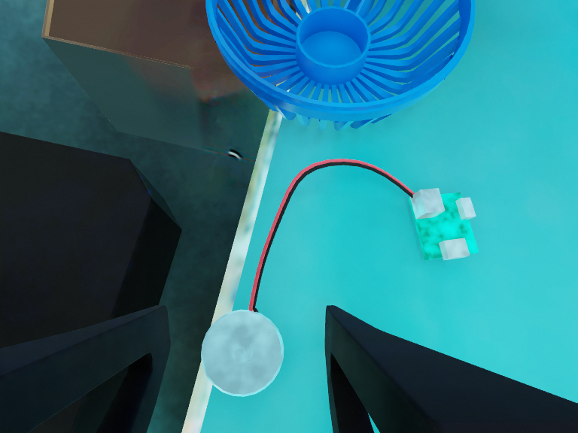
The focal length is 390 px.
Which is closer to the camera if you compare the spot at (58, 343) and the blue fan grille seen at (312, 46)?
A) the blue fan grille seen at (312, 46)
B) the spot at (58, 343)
B
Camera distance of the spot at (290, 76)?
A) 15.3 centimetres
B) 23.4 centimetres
A
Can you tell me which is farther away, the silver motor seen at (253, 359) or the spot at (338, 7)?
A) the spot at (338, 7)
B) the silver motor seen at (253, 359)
A
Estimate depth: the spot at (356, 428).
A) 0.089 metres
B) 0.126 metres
A
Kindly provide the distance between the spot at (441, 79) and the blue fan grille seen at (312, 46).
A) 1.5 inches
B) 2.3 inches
B
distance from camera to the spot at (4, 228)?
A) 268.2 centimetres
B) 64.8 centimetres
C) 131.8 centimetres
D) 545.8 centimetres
B
